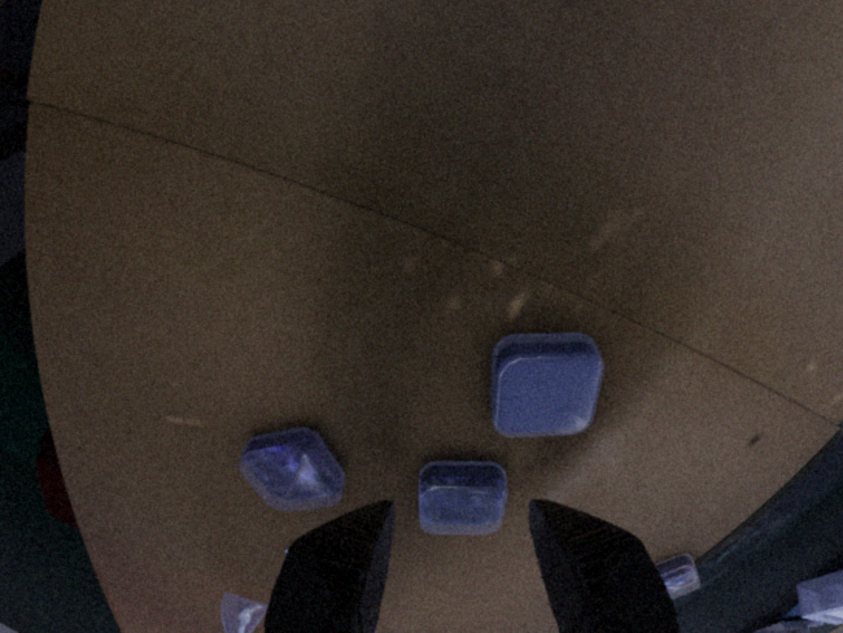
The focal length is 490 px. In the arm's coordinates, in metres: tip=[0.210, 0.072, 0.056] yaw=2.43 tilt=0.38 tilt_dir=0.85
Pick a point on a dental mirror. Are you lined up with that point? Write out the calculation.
Dental mirror: pixel (244, 614)
Spot straight below the gripper: (461, 493)
Offset right in the image ≈ -0.144 m
Offset up in the image ≈ -0.156 m
Image right, in the arm's axes = (cos(yaw), sin(yaw)) = (cos(2.43), sin(2.43)) = (-0.757, 0.653)
Image up, in the arm's axes = (-sin(yaw), cos(yaw)) = (-0.653, -0.757)
Move = offset right × image right + offset up × image up = -0.144 × (-0.757, 0.653) + (-0.156) × (-0.653, -0.757) = (0.211, 0.024) m
Target = tip + move = (0.210, 0.072) + (0.211, 0.024) = (0.421, 0.096) m
Distance to move = √(0.211² + 0.024²) = 0.212 m
Lined up (within 0.02 m)? 0.212 ≥ 0.02, so no
